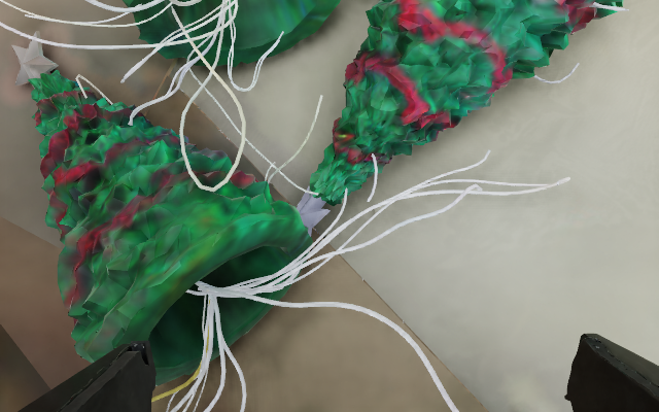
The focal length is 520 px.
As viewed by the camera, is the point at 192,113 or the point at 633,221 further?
the point at 192,113

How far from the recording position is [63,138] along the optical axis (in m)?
0.228

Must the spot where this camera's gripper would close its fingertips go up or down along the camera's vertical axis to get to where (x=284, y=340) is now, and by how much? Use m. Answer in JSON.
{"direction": "down", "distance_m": 0.037}

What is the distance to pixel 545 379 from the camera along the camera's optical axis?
247mm

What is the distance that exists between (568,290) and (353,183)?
11.5 cm

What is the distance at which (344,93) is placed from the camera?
0.270 metres

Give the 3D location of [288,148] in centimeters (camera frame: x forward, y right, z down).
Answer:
(27.2, -2.1, -3.0)

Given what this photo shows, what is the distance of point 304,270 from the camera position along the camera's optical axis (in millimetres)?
259

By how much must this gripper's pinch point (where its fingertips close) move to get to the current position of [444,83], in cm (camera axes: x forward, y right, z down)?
(11.5, 4.2, -8.1)

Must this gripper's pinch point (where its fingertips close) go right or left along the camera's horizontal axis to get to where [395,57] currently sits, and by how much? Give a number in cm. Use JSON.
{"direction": "right", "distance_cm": 2.2}

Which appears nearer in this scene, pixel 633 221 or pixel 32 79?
pixel 633 221

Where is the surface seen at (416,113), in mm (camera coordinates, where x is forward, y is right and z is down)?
(214, 36, -38)

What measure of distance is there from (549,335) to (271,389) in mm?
138

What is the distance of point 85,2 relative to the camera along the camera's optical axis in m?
0.286

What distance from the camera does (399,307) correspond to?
0.848 feet

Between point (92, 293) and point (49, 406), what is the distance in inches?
4.56

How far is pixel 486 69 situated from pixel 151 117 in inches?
6.82

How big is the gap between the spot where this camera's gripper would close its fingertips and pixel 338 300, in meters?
0.158

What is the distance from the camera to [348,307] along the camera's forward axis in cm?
18.7

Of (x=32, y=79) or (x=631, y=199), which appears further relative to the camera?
(x=32, y=79)

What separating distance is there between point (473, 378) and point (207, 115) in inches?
7.54

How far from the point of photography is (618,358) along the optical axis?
0.084 metres

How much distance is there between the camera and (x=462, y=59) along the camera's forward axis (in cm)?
20.1

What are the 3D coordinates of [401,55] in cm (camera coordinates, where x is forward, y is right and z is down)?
(21.3, 2.9, -6.2)
